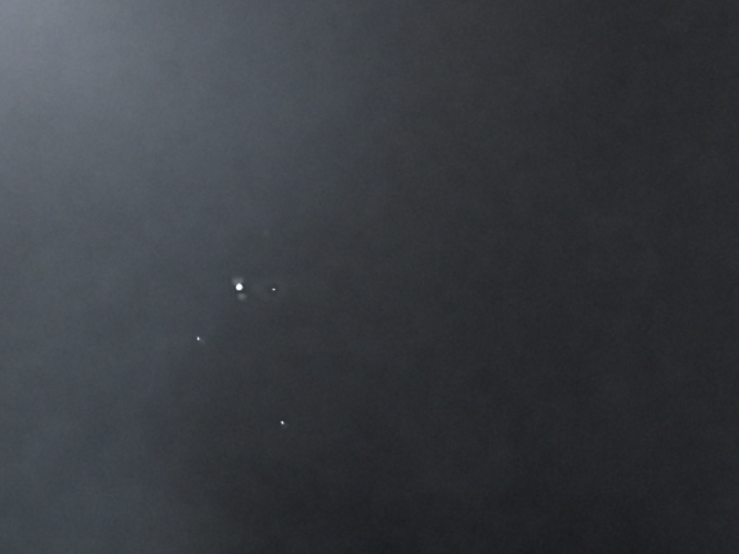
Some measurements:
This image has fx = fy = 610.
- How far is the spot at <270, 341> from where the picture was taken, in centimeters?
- 12 cm
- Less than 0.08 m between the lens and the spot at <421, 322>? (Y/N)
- N
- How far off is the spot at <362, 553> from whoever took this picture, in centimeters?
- 12 cm
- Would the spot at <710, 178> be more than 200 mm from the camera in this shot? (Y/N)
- N
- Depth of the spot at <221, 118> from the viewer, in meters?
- 0.12 m
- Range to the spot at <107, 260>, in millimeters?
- 120 mm
